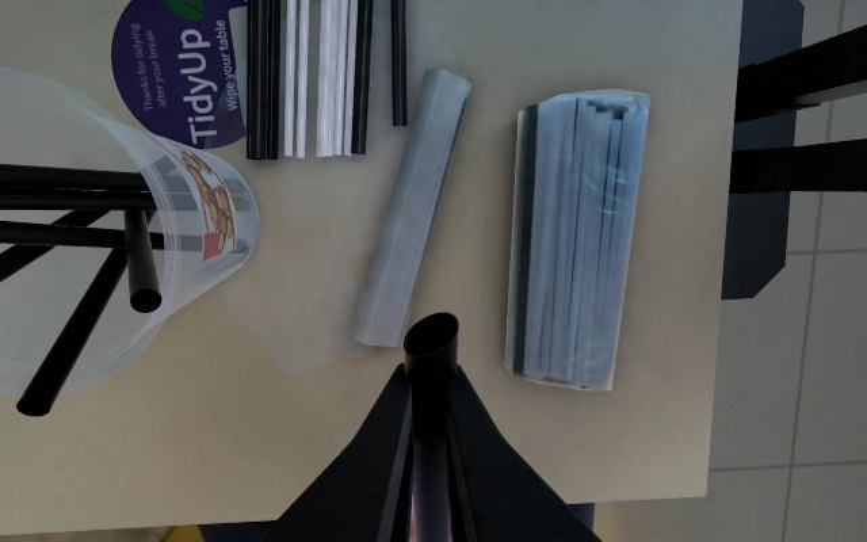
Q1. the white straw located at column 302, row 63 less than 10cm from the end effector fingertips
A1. no

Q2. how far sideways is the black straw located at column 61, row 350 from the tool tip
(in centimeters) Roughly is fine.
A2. Should be 17cm to the left.

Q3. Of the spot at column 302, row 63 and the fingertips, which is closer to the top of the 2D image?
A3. The spot at column 302, row 63 is closer to the top edge than the fingertips.

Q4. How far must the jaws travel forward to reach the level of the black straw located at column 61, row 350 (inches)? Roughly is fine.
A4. Around 3in to go.

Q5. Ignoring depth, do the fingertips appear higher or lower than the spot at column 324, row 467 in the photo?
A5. The fingertips are higher in the photo.

